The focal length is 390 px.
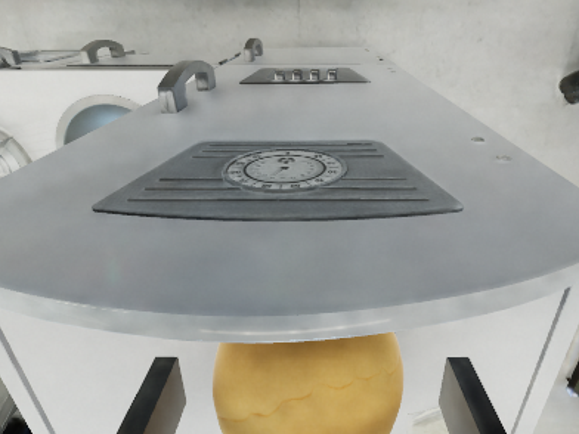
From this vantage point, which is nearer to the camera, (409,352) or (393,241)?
(393,241)

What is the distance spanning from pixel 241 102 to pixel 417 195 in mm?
215

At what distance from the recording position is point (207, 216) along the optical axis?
0.138 meters

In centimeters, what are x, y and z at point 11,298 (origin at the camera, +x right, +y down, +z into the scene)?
(-7.4, 2.2, 10.9)

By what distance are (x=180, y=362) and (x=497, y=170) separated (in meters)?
0.169

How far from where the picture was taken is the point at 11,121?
532mm

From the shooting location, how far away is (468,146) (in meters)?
0.204

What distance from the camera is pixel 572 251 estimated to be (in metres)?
0.111

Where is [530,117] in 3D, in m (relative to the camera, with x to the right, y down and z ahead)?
(0.587, -0.240, 0.901)

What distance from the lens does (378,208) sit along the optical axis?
0.139 metres

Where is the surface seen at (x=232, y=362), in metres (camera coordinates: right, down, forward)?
(-0.017, 0.044, 0.117)

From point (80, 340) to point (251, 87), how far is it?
0.286m

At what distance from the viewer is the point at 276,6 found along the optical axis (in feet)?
2.757

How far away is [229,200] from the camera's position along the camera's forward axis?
149 mm

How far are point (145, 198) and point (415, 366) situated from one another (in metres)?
0.137

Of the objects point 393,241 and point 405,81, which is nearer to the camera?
point 393,241

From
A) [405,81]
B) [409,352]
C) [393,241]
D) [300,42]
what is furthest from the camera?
[300,42]

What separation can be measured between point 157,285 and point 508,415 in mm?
183

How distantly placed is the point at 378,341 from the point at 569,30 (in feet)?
3.322

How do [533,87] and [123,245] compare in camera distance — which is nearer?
[123,245]

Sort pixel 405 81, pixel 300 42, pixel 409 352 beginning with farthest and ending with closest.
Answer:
pixel 300 42 → pixel 405 81 → pixel 409 352

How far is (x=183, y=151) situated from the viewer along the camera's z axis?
0.680 feet

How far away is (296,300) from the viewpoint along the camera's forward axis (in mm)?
97
